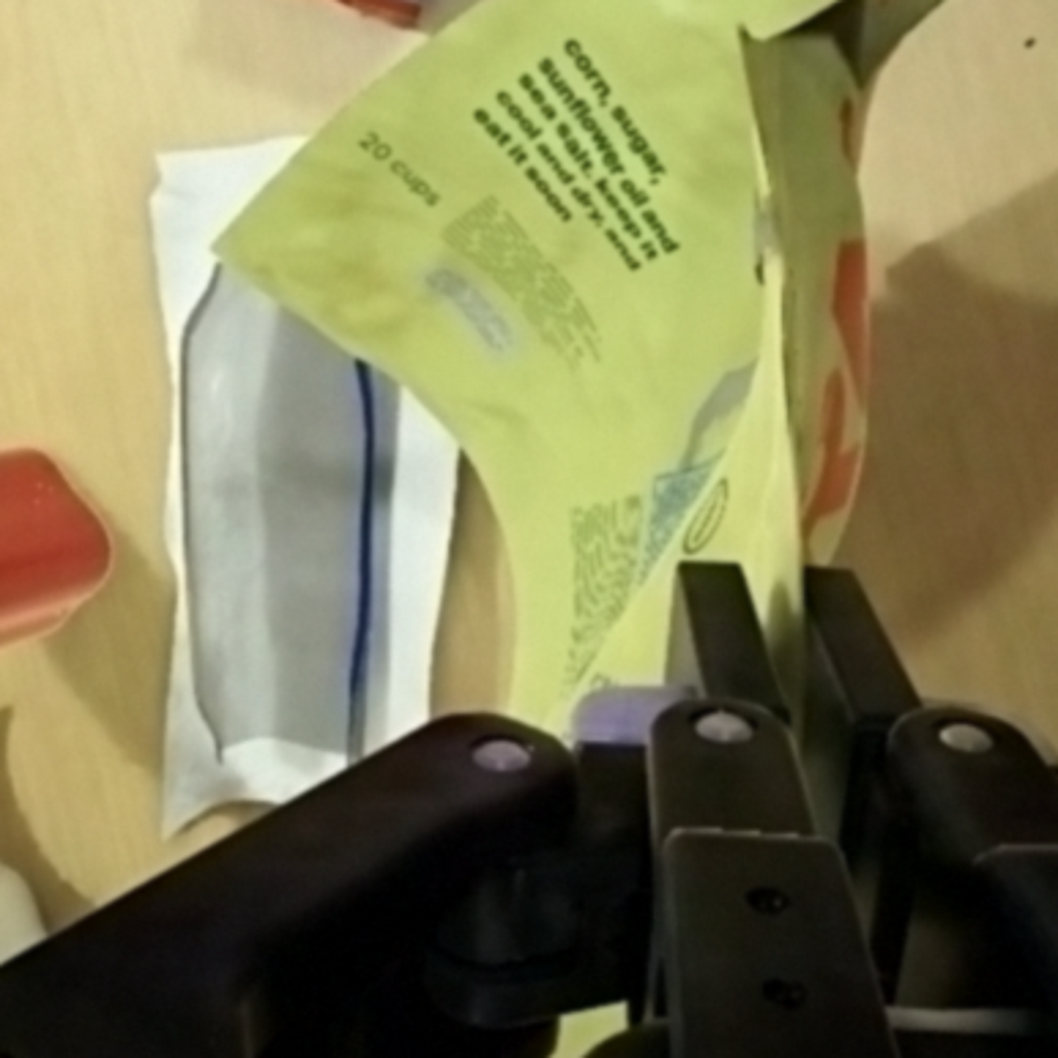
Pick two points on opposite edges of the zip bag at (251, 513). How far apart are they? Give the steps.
Actual size ~ 7.7 cm
Edges: (183, 513), (374, 513)
Apparent size = 374 - 183 = 191 px
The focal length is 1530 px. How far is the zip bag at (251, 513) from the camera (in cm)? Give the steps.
Depth = focal length * actual size / apparent size = 1530 * 7.7 / 191 = 61.7 cm
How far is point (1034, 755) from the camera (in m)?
0.123
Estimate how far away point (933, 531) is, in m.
0.488
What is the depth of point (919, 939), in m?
0.117
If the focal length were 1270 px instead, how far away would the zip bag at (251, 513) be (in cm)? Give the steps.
Depth = focal length * actual size / apparent size = 1270 * 7.7 / 191 = 51.2 cm
